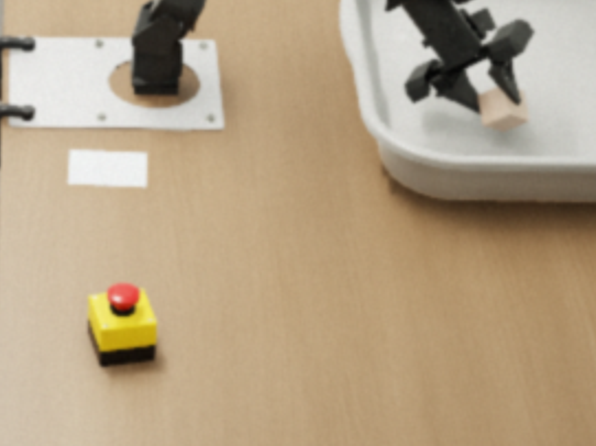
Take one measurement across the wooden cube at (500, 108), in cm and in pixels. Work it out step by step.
Physical span ≈ 6.2 cm
Endpoints: (481, 112), (527, 104)
Apparent span = √((527 - 481)² + (112 - 104)²) = 47 px
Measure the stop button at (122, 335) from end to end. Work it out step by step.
Physical span ≈ 9.7 cm
Endpoints: (122, 283), (122, 364)
Apparent span = 364 - 283 = 81 px
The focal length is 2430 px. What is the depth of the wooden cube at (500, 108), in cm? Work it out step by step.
Distance = focal length · physical span / apparent span = 2430 · 6.2 / 47 = 320.6 cm
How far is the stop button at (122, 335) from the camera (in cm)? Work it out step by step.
Distance = focal length · physical span / apparent span = 2430 · 9.7 / 81 = 291.0 cm
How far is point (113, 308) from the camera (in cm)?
284.5
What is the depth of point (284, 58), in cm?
340.1
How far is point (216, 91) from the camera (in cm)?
332.2
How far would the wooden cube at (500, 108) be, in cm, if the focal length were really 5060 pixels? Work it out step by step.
Distance = focal length · physical span / apparent span = 5060 · 6.2 / 47 = 667.5 cm
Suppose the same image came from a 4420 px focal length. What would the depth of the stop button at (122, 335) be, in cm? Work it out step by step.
Distance = focal length · physical span / apparent span = 4420 · 9.7 / 81 = 529.3 cm
